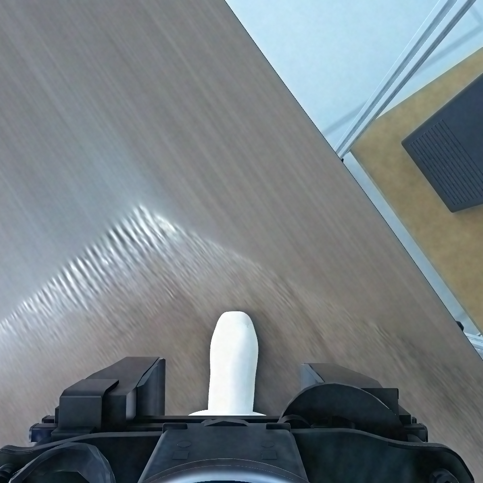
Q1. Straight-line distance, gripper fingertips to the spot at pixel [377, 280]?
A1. ~103 mm.

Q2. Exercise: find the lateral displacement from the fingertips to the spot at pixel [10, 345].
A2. Left: 115 mm.

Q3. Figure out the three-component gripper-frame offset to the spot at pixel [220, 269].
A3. Left: 8 mm / up: 45 mm / forward: 63 mm.

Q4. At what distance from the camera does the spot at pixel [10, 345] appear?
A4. ~220 mm.

